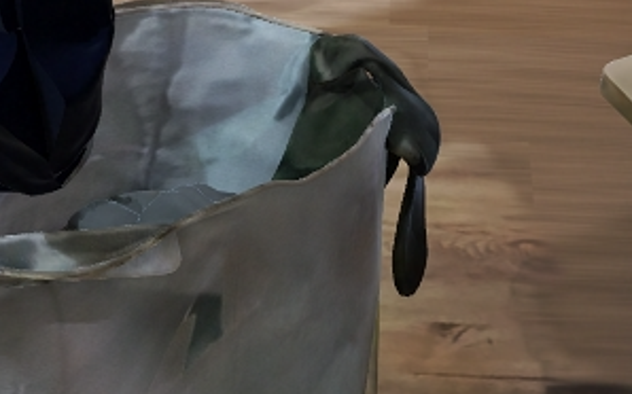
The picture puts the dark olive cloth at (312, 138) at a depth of 3 ft.
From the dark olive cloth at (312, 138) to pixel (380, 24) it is 4 ft.
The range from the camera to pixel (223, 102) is 4 ft.
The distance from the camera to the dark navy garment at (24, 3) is 2 ft.
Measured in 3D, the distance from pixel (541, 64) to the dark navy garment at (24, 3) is 5 ft.
